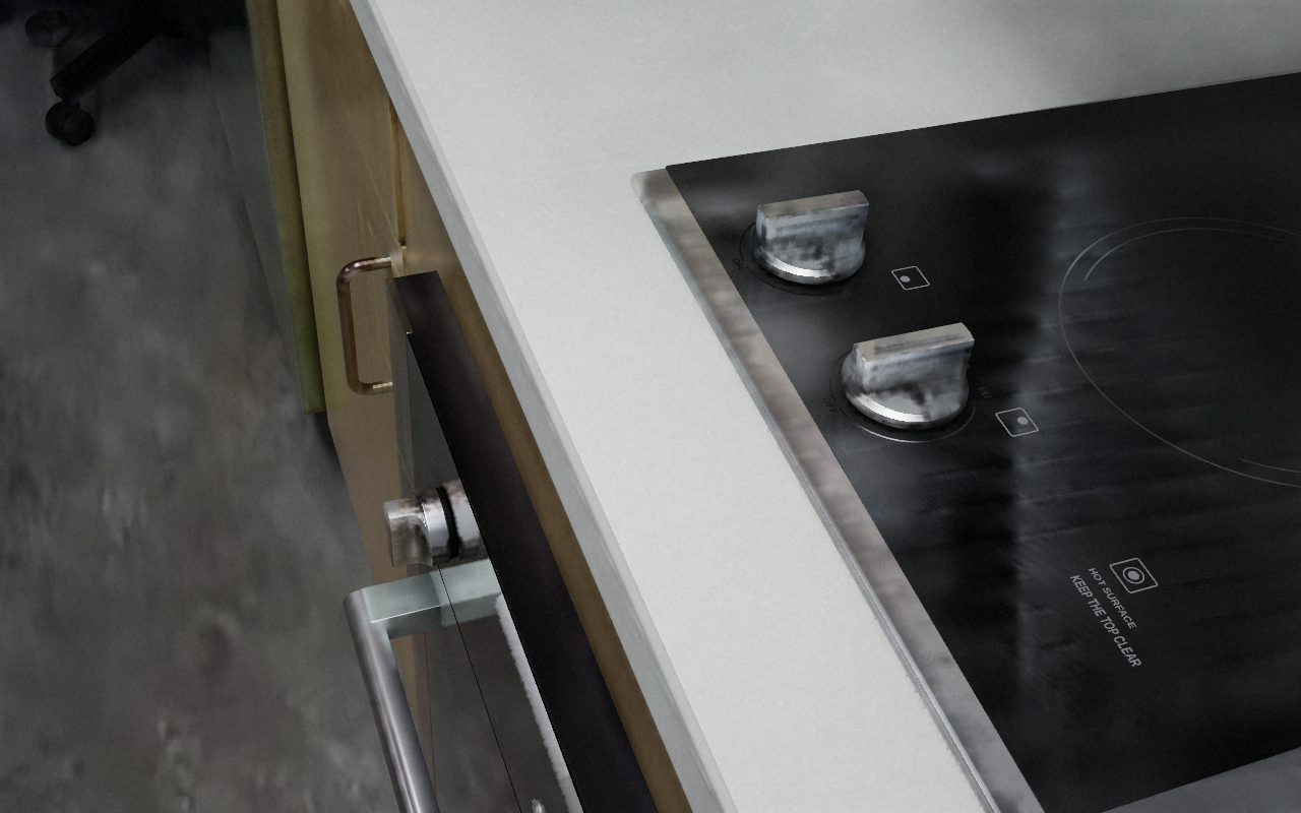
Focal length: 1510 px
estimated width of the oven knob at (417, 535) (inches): 1.3
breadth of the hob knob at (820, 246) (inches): 1.6
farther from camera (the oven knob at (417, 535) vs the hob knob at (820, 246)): oven knob
